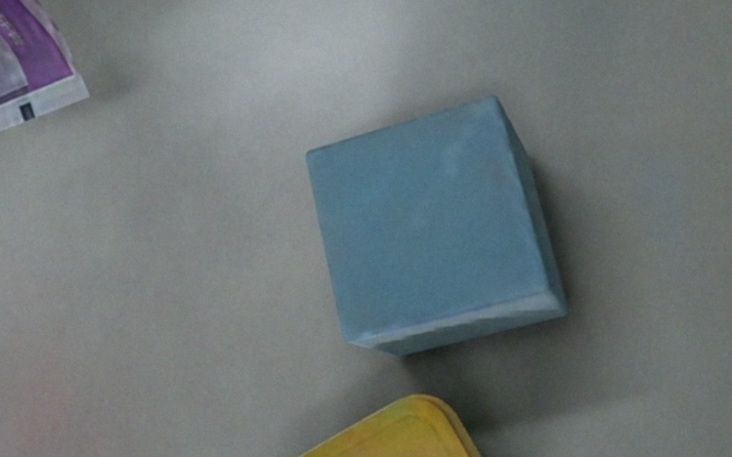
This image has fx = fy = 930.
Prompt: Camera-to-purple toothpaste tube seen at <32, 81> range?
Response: About 36.6 centimeters.

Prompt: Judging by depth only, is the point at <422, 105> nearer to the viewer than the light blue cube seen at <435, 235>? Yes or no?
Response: No.

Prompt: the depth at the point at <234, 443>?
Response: About 39.2 centimeters.

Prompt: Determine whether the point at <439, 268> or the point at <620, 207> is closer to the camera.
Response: The point at <439, 268>.

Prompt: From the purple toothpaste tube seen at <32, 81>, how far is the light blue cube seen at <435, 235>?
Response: About 17.5 centimeters.

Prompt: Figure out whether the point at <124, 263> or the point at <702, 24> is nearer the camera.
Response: The point at <702, 24>.

